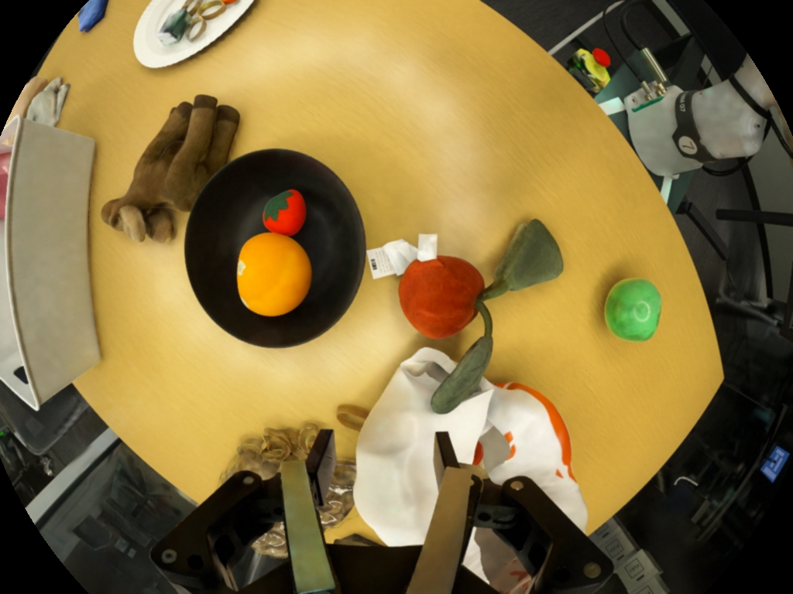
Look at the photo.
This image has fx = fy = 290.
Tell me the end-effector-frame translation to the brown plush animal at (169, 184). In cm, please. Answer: 21.8 centimetres to the left; 18.0 centimetres up; 9.3 centimetres forward
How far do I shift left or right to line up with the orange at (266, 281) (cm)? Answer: 9.6 centimetres to the left
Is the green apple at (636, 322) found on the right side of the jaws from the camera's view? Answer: yes
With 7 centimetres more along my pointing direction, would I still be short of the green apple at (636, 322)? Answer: yes
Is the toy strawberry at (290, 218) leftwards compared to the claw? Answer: yes
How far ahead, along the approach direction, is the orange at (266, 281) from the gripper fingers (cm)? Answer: 8.3 centimetres
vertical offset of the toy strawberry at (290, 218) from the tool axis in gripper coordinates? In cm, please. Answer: 13.4 centimetres up
